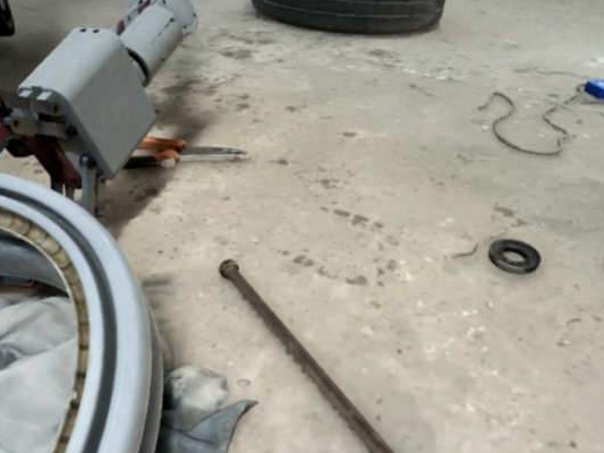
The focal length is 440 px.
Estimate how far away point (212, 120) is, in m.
0.622
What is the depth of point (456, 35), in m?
1.139
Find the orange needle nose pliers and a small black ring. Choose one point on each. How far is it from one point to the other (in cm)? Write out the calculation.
Orange needle nose pliers: pixel (186, 153), depth ≈ 52.1 cm
Small black ring: pixel (498, 248), depth ≈ 42.8 cm
Offset across the image ≈ 35.9 cm
Depth offset = 52.1 − 42.8 = 9.3 cm
Distance = √(offset across the image² + depth offset²) = √(35.9² + 9.3²) = 37.1 cm
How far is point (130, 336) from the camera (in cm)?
19.6
